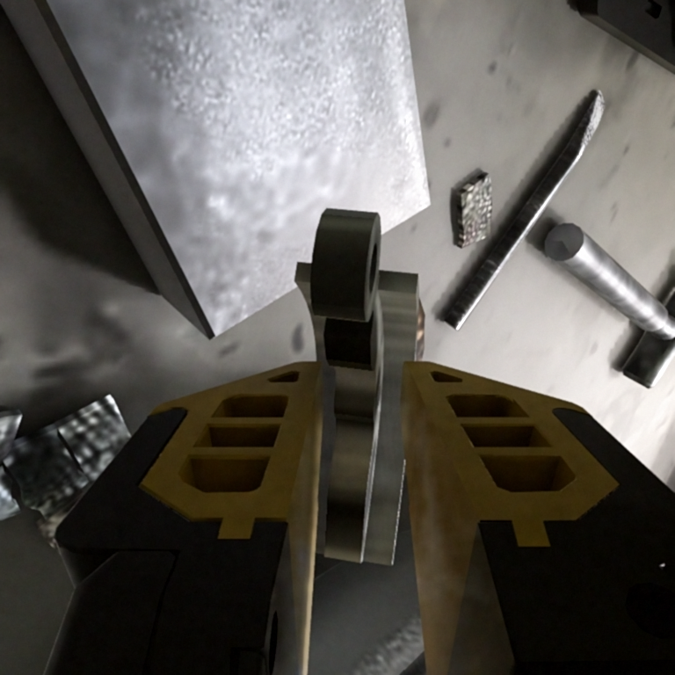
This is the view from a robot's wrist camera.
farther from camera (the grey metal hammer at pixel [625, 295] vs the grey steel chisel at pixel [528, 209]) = grey metal hammer
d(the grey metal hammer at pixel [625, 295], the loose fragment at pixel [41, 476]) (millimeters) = 329
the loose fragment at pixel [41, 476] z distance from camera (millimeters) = 218
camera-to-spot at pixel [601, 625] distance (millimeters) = 65
